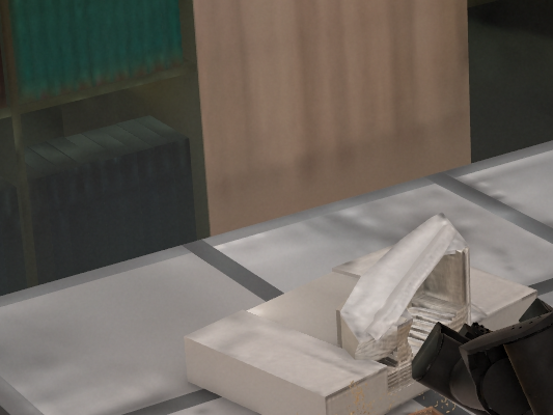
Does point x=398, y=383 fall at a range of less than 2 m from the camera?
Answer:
nope
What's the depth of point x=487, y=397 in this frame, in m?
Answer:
about 2.83 m
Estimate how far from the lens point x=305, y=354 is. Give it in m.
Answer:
about 3.81 m
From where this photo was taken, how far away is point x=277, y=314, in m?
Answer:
about 3.97 m
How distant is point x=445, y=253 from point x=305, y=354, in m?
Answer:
about 0.30 m
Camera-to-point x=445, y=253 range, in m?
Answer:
about 3.84 m
